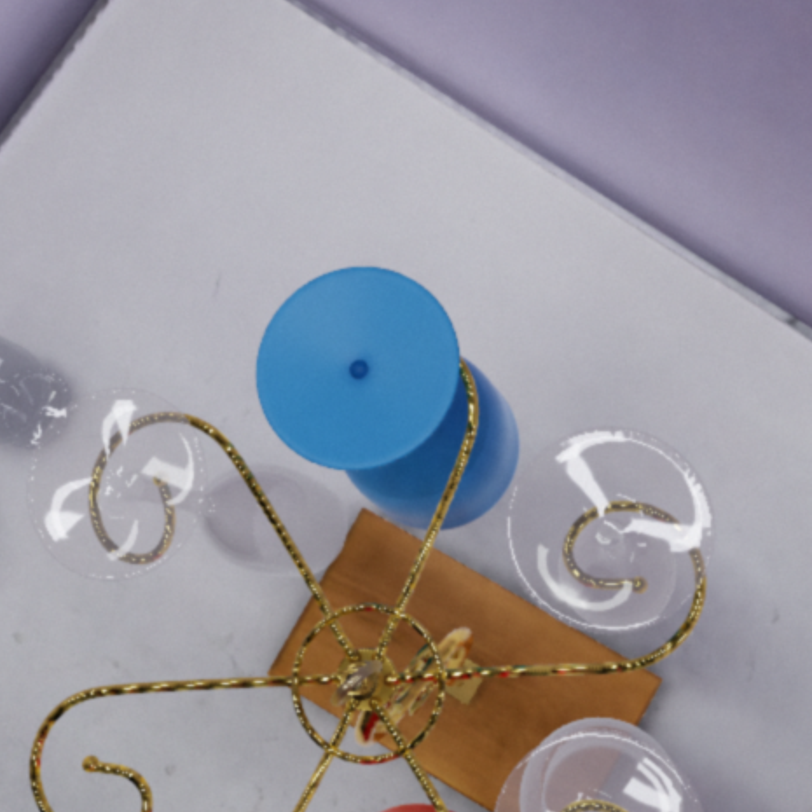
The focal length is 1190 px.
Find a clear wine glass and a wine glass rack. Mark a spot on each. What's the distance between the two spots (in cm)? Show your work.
Clear wine glass: at (610, 559), depth: about 40.5 cm
Wine glass rack: at (453, 639), depth: about 58.3 cm
Offset in the image plane: about 7.7 cm
Depth offset = 58.3 - 40.5 = 17.8 cm
Distance = sqrt(offset in the image plane^2 + depth offset^2) = sqrt(7.7^2 + 17.8^2) = 19.4 cm
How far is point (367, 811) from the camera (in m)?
0.74
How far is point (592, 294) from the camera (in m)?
0.77
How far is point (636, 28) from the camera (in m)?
0.54
